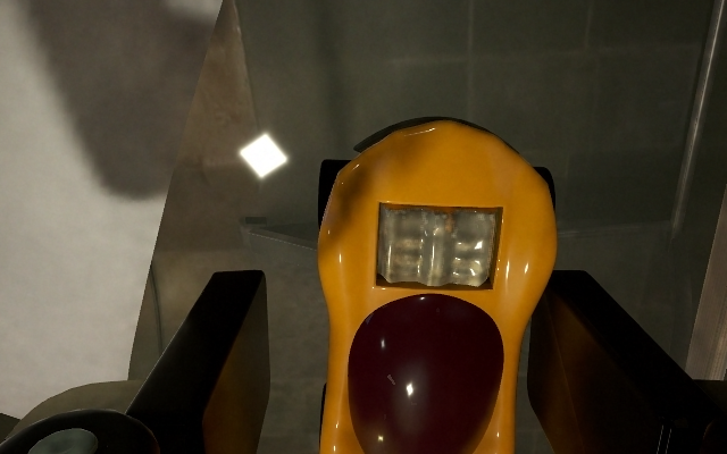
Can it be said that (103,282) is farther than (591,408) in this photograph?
Yes

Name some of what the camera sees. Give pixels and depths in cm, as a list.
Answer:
- orange car (404, 297): 7.8 cm

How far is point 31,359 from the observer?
100mm

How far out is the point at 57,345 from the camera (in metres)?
0.098

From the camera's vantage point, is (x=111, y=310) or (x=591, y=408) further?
(x=111, y=310)

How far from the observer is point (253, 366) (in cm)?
8.0

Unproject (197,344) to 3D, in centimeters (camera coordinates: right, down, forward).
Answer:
(-1.8, 1.3, 6.6)

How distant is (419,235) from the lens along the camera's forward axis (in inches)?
2.94

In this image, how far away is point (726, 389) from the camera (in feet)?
0.206

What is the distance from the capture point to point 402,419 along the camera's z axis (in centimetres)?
8.2

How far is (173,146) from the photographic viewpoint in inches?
3.09

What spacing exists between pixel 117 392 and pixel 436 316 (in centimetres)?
3.8

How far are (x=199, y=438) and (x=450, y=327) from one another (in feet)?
0.115

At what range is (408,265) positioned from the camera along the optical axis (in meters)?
0.077

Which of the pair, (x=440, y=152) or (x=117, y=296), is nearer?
(x=440, y=152)

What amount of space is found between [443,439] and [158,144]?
0.056 m

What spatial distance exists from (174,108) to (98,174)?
0.048ft

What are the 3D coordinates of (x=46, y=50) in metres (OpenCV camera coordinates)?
(-0.038, -0.021, 0.071)
